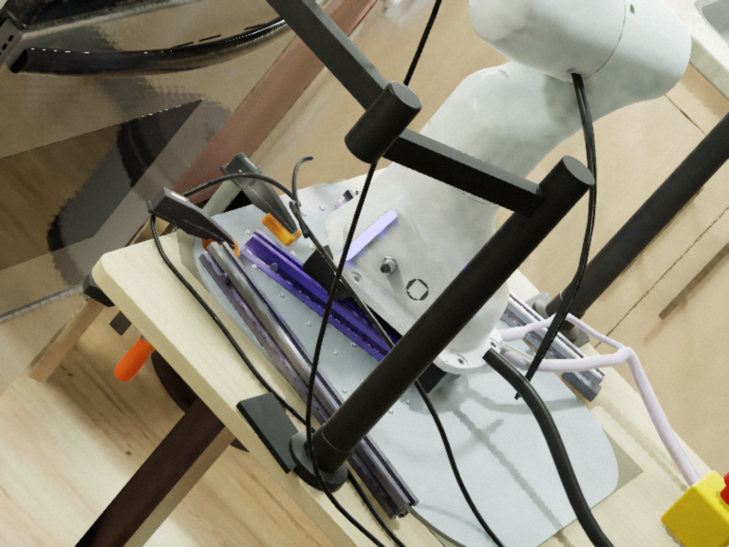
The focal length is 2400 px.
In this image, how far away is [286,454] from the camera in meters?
2.184

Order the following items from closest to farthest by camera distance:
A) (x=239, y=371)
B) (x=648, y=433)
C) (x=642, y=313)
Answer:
(x=239, y=371), (x=648, y=433), (x=642, y=313)

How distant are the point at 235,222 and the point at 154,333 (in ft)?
0.837

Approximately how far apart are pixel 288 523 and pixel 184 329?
4.752ft

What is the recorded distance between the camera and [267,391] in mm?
2256

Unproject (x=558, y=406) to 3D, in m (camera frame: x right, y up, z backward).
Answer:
(0.210, -0.144, -2.594)

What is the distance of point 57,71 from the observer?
241.1 centimetres

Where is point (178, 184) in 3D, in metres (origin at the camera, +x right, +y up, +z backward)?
(-0.290, 0.139, -3.751)

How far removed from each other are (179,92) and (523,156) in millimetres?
657

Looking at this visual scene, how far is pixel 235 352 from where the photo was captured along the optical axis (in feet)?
7.451

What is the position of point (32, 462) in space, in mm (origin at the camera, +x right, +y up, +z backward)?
(-466, -265, -3370)

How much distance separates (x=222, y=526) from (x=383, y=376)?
1.447 m

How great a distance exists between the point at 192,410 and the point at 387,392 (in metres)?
0.642

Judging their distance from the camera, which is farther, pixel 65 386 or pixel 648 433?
pixel 65 386

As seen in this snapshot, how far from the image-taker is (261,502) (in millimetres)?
3650

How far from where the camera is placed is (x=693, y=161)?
2612mm

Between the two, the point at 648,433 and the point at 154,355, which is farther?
the point at 154,355

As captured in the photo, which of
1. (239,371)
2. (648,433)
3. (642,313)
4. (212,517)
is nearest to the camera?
(239,371)

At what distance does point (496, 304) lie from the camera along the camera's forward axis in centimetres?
240.8

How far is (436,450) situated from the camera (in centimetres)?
236.1

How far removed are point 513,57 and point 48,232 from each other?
845 millimetres

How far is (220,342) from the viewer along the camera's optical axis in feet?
7.440

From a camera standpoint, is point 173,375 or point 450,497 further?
point 173,375
